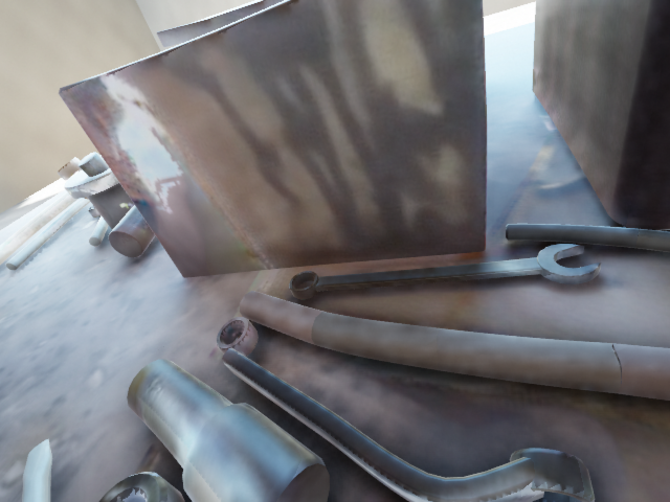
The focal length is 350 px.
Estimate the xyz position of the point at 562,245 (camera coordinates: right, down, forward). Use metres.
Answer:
(0.070, -0.002, 0.113)

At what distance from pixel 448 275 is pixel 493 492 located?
0.07 metres

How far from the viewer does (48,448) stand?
0.09 metres

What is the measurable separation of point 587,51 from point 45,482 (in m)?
0.21

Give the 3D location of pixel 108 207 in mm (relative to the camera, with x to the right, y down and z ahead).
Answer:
(-147, -28, 223)

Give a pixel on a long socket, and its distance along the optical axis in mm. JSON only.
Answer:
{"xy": [218, 428], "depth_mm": 75}

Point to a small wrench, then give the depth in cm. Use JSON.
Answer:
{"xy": [491, 270], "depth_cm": 11.3}

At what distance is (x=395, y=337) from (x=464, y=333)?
17 millimetres

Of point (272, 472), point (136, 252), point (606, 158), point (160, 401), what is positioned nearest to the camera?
point (272, 472)

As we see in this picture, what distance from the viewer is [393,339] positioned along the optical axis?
0.09m

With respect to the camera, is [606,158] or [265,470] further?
[606,158]

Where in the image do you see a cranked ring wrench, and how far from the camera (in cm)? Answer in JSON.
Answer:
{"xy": [542, 479], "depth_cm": 6.0}

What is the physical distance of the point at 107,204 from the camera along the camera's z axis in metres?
0.22

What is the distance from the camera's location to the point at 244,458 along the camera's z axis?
6.7 cm

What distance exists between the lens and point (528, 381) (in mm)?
81

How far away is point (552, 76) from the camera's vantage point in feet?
0.57

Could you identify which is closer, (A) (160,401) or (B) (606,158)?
(A) (160,401)

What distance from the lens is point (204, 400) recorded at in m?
0.09

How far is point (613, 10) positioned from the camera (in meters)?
0.10

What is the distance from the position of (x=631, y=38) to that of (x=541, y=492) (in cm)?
11.0
